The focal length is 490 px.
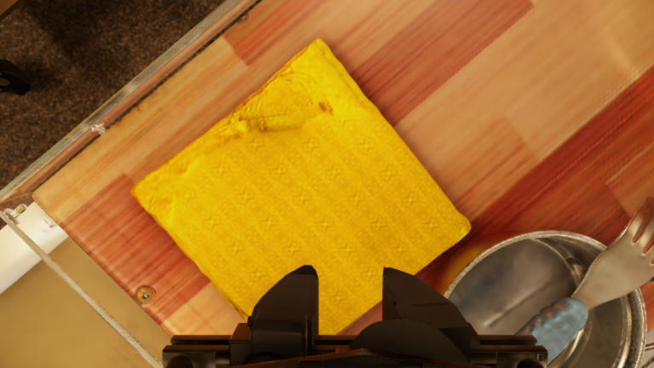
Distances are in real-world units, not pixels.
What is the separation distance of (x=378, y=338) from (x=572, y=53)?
6.88 inches

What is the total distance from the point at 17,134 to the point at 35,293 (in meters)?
0.475

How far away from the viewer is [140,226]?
20.7 centimetres

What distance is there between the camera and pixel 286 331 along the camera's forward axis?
121 mm

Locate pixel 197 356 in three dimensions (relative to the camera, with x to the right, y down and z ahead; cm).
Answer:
(-3.3, 4.4, 12.5)

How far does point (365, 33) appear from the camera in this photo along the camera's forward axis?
20.9cm

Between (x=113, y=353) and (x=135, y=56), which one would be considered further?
(x=135, y=56)

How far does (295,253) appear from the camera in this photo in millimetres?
210

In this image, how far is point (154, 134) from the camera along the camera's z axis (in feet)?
0.667

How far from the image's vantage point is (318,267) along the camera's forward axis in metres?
0.212

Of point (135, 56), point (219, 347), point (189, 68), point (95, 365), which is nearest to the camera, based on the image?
point (219, 347)

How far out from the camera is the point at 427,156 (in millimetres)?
220

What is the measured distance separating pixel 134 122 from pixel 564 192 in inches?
7.73

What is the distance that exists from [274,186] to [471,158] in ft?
0.297

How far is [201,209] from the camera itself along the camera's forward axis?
202mm

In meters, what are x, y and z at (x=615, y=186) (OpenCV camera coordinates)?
(0.138, 0.001, 0.234)

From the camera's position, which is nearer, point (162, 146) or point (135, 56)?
point (162, 146)
